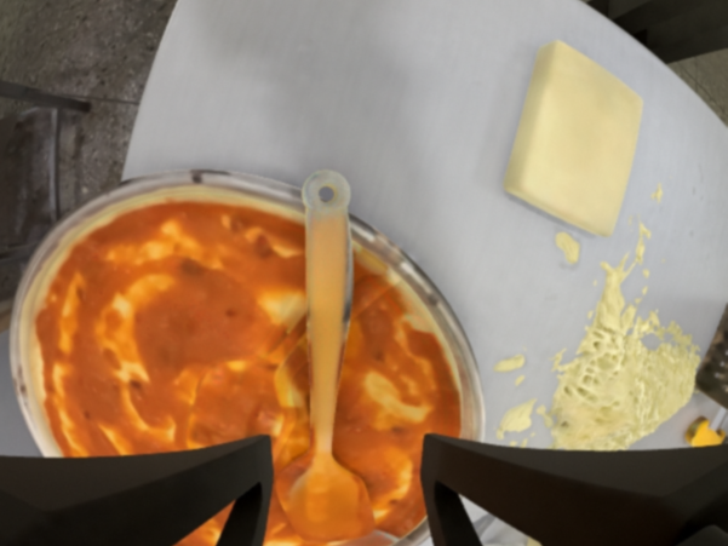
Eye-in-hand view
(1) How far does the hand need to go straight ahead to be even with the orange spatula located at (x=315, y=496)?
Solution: Around 0.13 meters forward.
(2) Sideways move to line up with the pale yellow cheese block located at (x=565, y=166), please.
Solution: Something like 0.12 meters to the right.
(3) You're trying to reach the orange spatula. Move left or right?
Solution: Left, that's it.
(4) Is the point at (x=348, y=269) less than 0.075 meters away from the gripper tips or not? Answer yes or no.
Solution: no
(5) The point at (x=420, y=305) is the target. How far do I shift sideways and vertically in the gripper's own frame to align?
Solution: The in-plane displacement from the gripper axis to the point at (x=420, y=305) amounts to 0.04 meters to the right and 0.03 meters up.
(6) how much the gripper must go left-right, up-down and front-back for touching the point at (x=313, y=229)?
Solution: To get to the point at (x=313, y=229): 0.01 meters to the left, 0.07 meters up and 0.08 meters forward.
